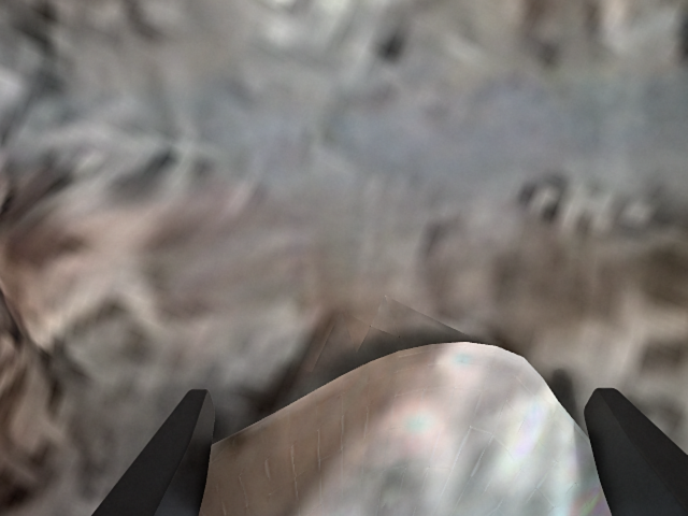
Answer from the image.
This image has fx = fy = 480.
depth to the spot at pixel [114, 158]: 5.4 inches
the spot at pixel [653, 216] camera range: 5.4 inches
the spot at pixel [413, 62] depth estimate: 5.2 inches
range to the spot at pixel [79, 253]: 4.6 inches
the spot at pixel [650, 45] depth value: 5.0 inches
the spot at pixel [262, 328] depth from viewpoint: 5.0 inches
